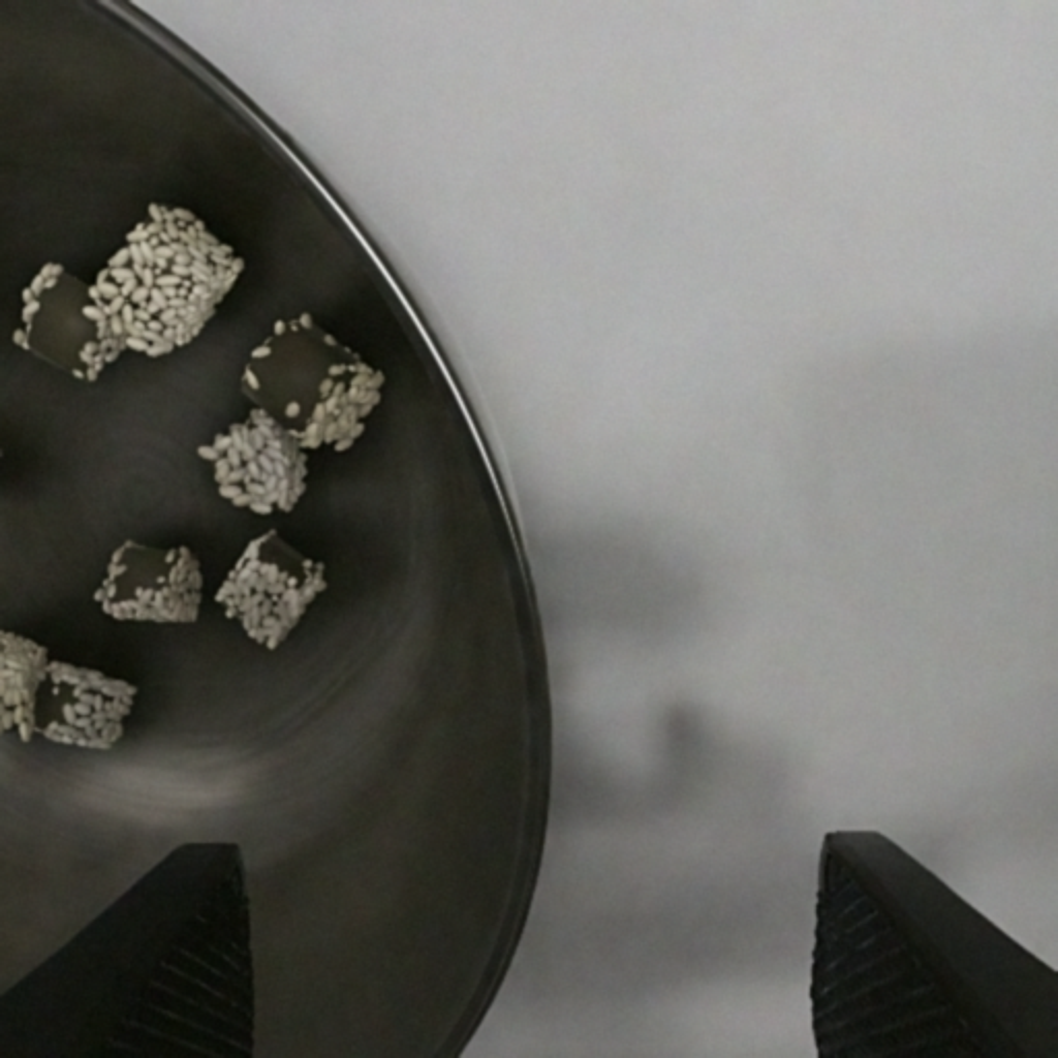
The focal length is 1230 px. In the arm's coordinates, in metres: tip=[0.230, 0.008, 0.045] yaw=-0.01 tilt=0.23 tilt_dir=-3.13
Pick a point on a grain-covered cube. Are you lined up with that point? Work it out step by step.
Grain-covered cube: pixel (271, 465)
Going straight down, the gripper lands at: (680, 487)
Gap right in the image ≈ -0.077 m
Gap up in the image ≈ 0.006 m
Image right, in the arm's axes = (cos(yaw), sin(yaw)) = (cos(-0.01), sin(-0.01)) = (1.000, -0.010)
Image up, in the arm's axes = (-sin(yaw), cos(yaw)) = (0.010, 1.000)
Move = gap right × image right + gap up × image up = -0.077 × (1.000, -0.010) + 0.006 × (0.010, 1.000) = (-0.077, 0.007) m
Goal = tip + move = (0.230, 0.008) + (-0.077, 0.007) = (0.153, 0.015) m
Distance to move = √((-0.077)² + 0.007²) = 0.077 m
Lined up (within 0.02 m)? 0.077 ≥ 0.02, so no
